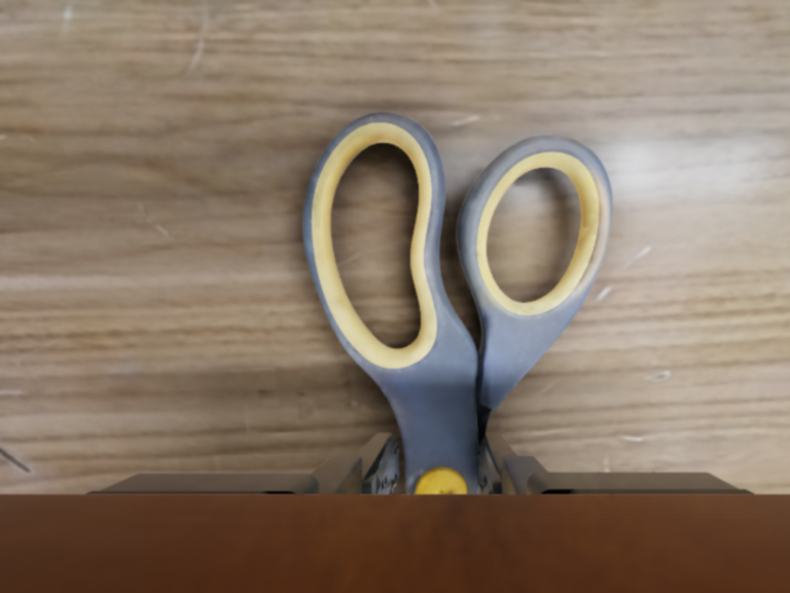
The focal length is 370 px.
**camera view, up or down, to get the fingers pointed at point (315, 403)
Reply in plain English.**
To aim directly at point (315, 403), the end effector must shift, in its own camera frame, up.

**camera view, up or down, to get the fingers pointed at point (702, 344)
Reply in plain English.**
To aim directly at point (702, 344), the end effector must shift, in its own camera frame, up.

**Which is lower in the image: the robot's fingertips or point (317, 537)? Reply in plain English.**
Point (317, 537) is lower in the image.

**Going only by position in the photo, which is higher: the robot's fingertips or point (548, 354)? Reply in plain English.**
Point (548, 354) is higher in the photo.

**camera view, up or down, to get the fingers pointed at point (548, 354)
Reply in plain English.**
To aim directly at point (548, 354), the end effector must shift, in its own camera frame, up.

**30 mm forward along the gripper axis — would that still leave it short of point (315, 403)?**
No

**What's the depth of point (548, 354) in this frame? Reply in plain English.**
In camera coordinates, point (548, 354) has a depth of 126 mm.

